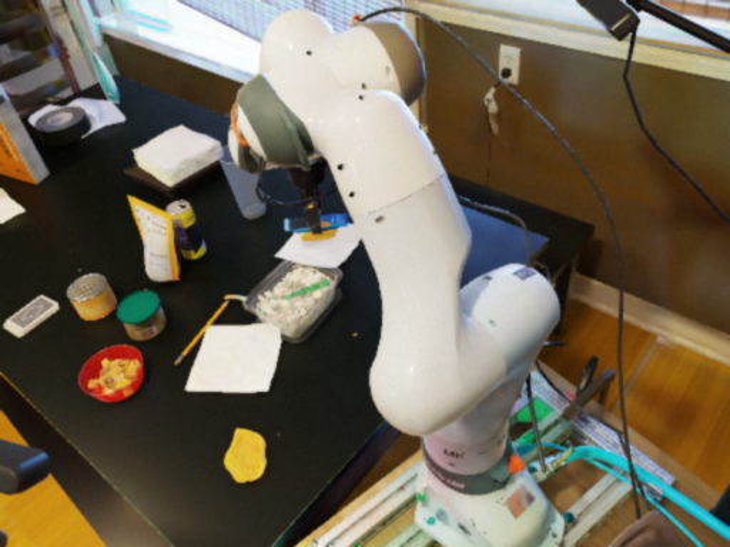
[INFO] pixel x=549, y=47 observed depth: 1.75m
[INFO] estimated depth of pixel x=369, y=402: 1.10m
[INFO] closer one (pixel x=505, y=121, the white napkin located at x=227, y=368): the white napkin located at x=227, y=368
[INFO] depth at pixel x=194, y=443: 1.07m
